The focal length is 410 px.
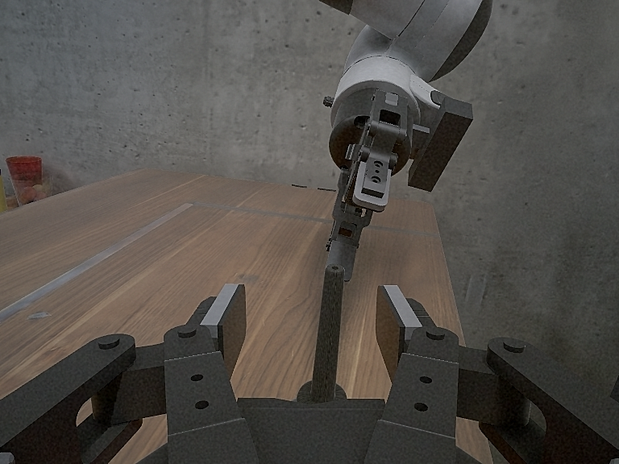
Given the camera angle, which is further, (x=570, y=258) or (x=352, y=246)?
(x=570, y=258)

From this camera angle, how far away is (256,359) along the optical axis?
38.7 centimetres

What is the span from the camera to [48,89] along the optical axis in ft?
3.50

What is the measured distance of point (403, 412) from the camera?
2.82 inches

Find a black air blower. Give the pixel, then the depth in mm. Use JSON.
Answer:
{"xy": [328, 344], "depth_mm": 131}

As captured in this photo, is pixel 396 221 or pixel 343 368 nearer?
pixel 343 368

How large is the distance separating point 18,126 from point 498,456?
160.7 centimetres

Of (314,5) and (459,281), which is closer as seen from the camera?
(314,5)

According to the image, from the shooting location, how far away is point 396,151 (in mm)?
365

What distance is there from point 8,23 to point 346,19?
0.85 metres

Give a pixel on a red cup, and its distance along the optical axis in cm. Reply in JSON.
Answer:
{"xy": [20, 165], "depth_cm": 104.6}

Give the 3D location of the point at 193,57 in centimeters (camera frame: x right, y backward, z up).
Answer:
(-27.2, -95.7, 40.8)

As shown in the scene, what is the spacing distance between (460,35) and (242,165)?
27.98 inches

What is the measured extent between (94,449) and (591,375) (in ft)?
3.97

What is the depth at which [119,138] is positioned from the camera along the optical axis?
106.7 centimetres

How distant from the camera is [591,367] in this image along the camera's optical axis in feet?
3.27

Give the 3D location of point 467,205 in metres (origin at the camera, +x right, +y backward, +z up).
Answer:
(0.359, -0.933, 0.062)

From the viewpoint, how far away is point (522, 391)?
0.09 meters

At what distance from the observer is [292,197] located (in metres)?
0.90
